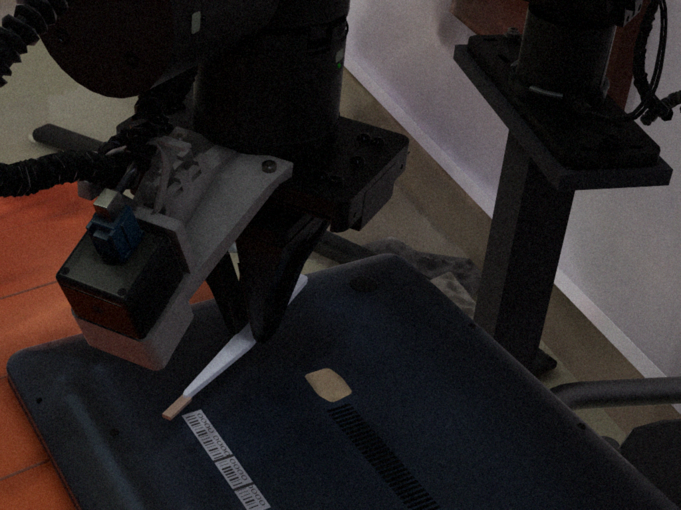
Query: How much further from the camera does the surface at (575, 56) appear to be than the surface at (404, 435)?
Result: 28.3 centimetres.
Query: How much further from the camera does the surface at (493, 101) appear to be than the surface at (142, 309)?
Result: 45.0 centimetres.
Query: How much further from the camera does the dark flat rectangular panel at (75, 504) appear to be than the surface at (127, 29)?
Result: 12.2 centimetres.
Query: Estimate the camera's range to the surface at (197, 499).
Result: 43.5 centimetres.
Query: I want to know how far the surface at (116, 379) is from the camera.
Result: 49.0 centimetres.
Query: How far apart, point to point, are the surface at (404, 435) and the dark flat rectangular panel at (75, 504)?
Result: 13.8 centimetres.
